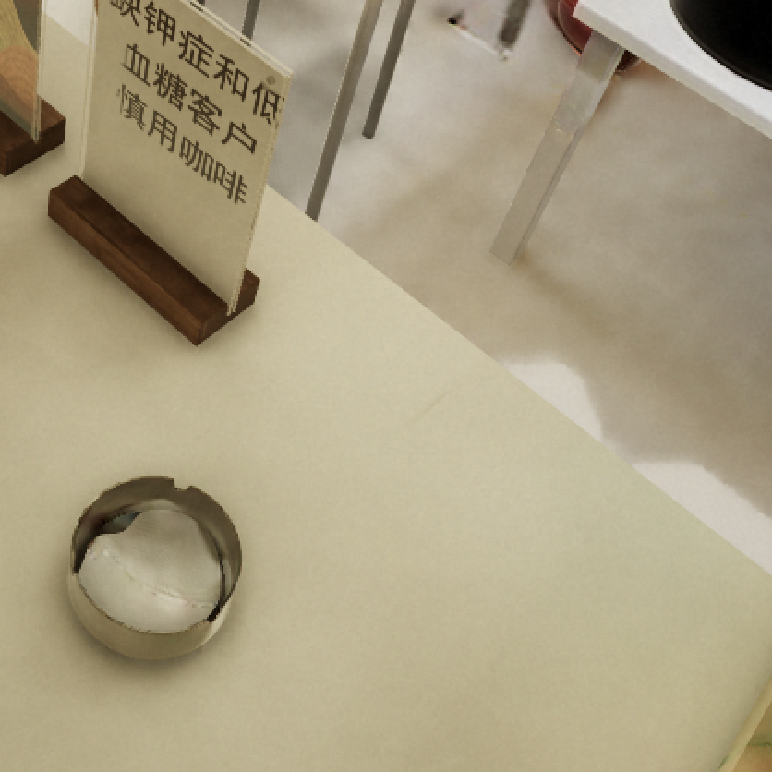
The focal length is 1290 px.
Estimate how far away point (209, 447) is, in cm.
69.1
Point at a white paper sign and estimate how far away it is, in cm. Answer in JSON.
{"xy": [213, 106], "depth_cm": 65.3}
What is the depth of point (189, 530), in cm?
64.5
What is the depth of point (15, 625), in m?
0.612
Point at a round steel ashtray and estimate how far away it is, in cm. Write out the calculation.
Location: (133, 580)
Endpoints: (155, 476), (155, 658)
Apparent span = 658 − 476 = 182 px
Real span ≈ 8.6 cm
Distance = focal length × real span / apparent span = 1290 × 8.6 / 182 = 61.0 cm
